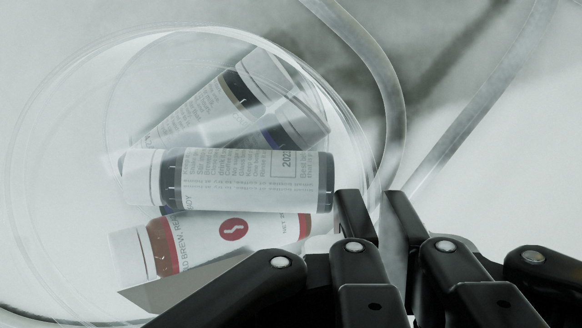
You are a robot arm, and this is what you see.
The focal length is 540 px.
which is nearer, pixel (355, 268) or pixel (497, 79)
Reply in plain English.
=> Pixel (355, 268) is closer.
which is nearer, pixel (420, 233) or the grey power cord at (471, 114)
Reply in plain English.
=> Pixel (420, 233) is closer.
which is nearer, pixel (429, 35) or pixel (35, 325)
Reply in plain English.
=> Pixel (429, 35) is closer.
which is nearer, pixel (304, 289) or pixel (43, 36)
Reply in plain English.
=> Pixel (304, 289) is closer.
